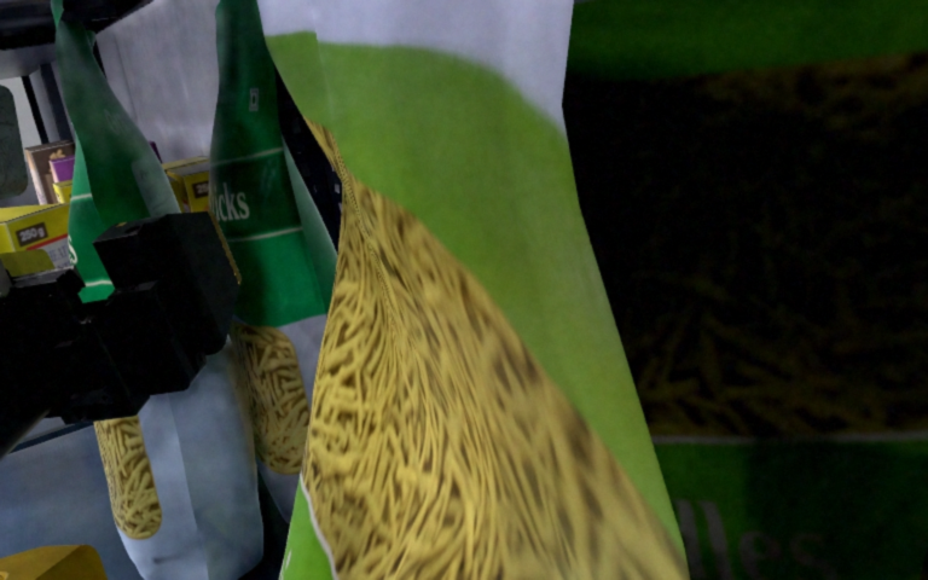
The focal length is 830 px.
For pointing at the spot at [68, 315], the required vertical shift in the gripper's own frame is down.
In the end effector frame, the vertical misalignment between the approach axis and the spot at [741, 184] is 2 centimetres up.
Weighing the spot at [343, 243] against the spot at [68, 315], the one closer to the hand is the spot at [343, 243].
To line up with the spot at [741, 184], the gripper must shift right.
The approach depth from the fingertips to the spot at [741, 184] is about 8 centimetres.
